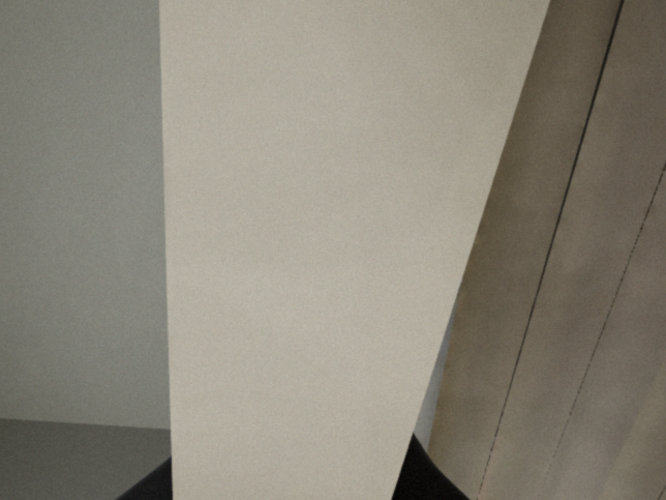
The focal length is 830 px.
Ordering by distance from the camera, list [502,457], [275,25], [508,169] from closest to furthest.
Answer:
[275,25]
[508,169]
[502,457]

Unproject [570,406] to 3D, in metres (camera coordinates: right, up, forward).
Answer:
(0.037, -0.025, 0.130)

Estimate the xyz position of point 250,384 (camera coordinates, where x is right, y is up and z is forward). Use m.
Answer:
(-0.003, -0.006, 0.034)

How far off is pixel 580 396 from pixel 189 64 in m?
0.117

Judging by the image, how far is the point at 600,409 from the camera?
0.429 ft

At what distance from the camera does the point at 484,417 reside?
0.133 meters

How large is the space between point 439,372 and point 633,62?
58 millimetres

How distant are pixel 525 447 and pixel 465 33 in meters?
0.124

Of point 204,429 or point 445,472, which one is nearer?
point 204,429

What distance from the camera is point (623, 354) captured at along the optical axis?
12.2cm

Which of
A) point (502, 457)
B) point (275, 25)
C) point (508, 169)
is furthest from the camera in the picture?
point (502, 457)

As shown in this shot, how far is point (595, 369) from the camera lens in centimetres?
12.4

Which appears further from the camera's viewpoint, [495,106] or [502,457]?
[502,457]

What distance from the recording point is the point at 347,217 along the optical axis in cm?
2.8

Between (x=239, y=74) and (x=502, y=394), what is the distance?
11.3 cm

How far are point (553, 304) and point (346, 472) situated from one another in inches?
3.28

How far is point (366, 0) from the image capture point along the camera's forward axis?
0.073 feet

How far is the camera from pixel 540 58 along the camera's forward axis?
0.092 meters

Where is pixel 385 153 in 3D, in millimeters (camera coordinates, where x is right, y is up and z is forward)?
(2, 3, 26)

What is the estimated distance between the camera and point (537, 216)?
0.348 ft

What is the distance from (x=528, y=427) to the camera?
134mm

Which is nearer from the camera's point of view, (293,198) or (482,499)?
(293,198)

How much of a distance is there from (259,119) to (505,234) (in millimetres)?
87
